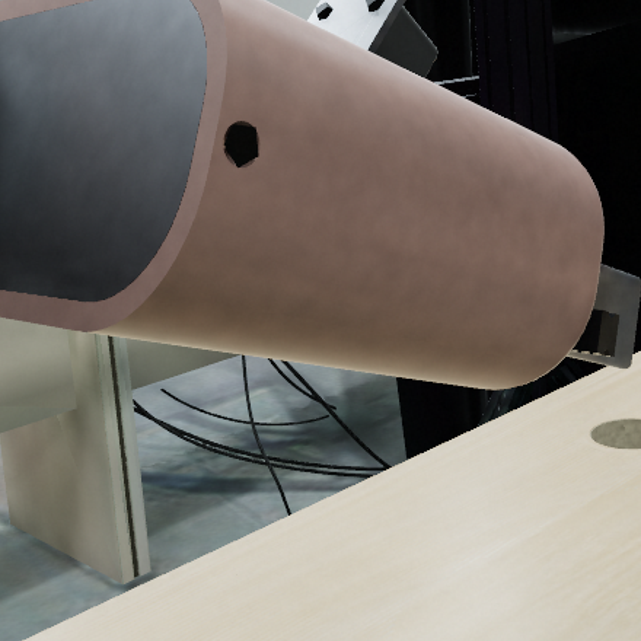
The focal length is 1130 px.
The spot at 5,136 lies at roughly 16.5 cm from the camera.
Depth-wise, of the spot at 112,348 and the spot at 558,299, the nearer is the spot at 558,299.
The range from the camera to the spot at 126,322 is 13.5 cm.
